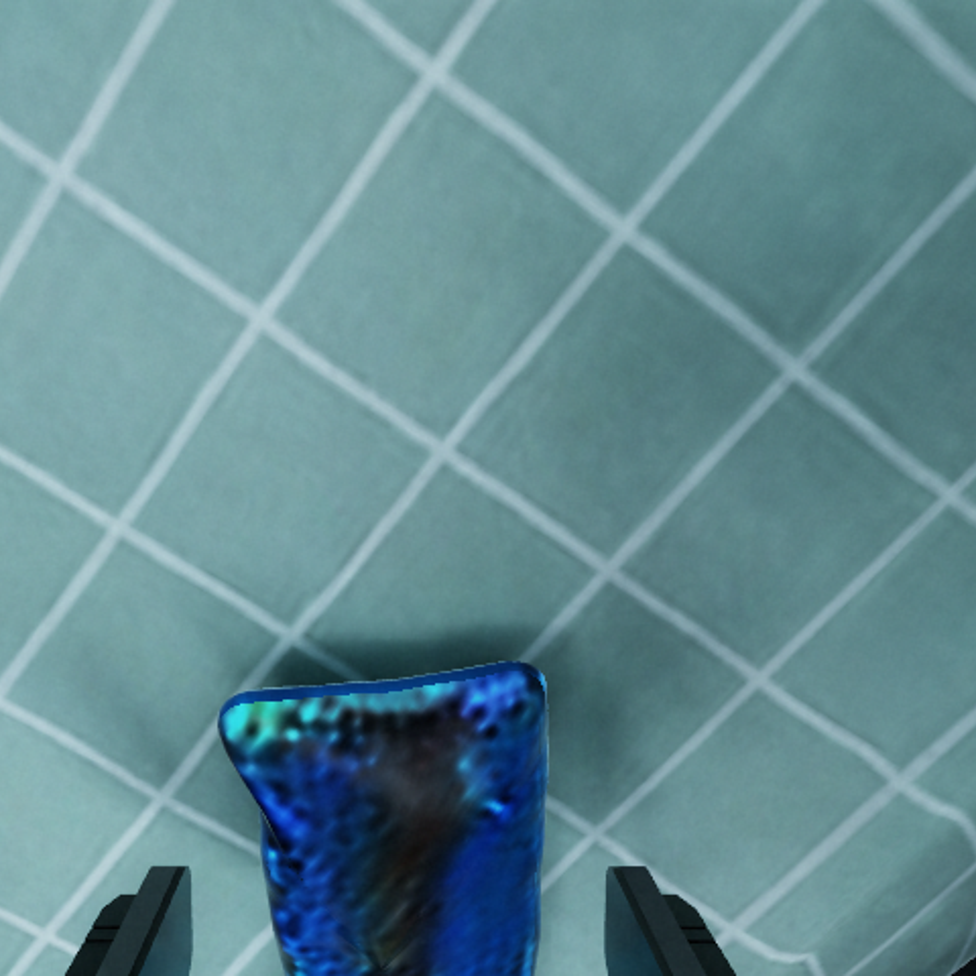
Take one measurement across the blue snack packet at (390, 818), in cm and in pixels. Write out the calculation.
True span ≈ 5.4 cm
Edges: (260, 818), (544, 818)
Span in pixels = 544 - 260 = 284 px
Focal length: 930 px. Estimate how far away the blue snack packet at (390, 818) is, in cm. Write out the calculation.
Depth = focal length * true span / span in pixels = 930 * 5.4 / 284 = 17.7 cm
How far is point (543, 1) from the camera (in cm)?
14.0
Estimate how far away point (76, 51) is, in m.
0.143
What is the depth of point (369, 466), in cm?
16.7
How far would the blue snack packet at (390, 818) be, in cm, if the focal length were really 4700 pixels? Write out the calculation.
Depth = focal length * true span / span in pixels = 4700 * 5.4 / 284 = 89.4 cm
